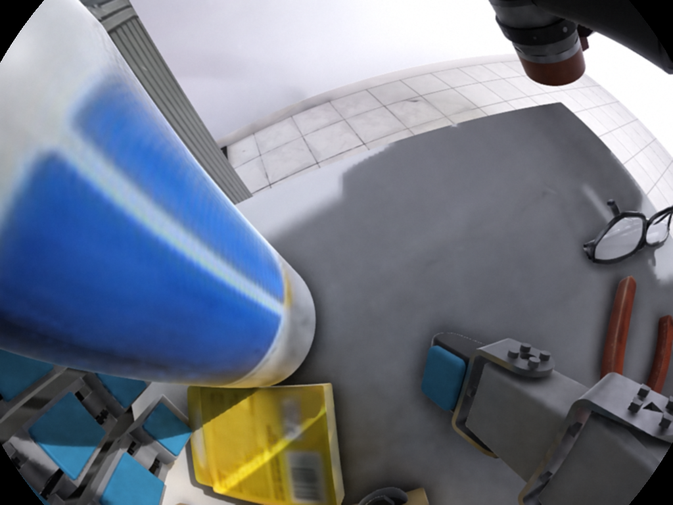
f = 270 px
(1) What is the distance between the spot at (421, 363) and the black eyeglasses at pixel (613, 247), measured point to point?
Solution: 148 mm
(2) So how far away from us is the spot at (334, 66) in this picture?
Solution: 1489 mm
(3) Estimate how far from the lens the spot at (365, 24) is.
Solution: 1271 mm
